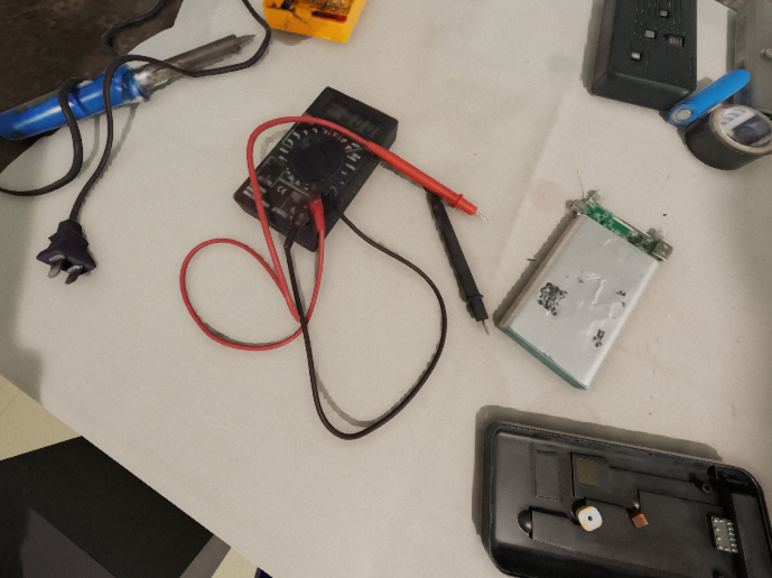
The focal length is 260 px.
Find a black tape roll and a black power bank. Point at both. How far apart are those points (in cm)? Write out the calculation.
Black tape roll: at (708, 142), depth: about 20.7 cm
Black power bank: at (647, 72), depth: about 21.5 cm
Gap in the image plane: about 7.3 cm
Depth gap = 21.5 - 20.7 = 0.8 cm
Distance = sqrt(gap in the image plane^2 + depth gap^2) = sqrt(7.3^2 + 0.8^2) = 7.3 cm
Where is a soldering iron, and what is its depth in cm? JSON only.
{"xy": [25, 114], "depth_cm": 21.6}
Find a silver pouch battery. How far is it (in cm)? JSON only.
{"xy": [586, 297], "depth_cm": 17.4}
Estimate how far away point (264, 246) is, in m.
0.20
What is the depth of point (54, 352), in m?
0.18
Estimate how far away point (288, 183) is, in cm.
19.1
